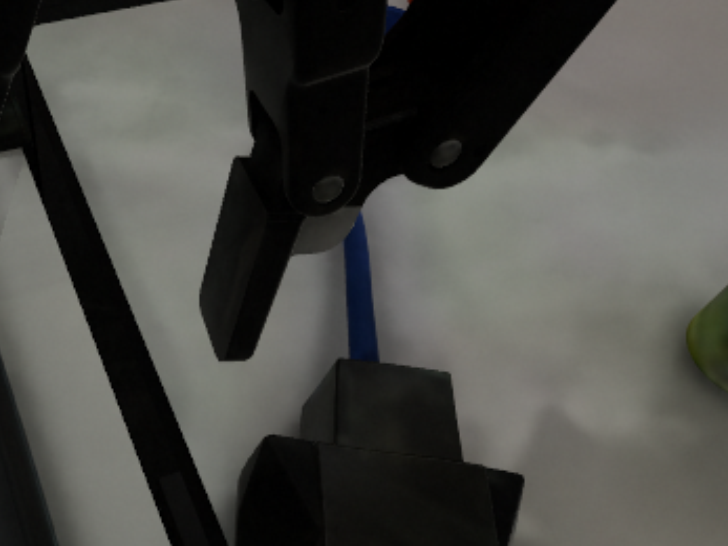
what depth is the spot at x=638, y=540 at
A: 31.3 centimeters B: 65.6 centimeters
A
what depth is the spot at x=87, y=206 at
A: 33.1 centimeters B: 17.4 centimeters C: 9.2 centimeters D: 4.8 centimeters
A
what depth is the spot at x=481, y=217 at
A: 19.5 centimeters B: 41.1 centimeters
B
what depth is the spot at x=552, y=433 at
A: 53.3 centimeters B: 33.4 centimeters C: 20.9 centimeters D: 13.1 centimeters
B
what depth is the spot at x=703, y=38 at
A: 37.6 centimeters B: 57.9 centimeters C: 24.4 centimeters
B
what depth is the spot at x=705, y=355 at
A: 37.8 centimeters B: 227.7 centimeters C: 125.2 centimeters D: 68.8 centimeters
A
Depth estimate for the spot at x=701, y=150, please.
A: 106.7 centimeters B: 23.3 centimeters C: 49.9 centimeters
C
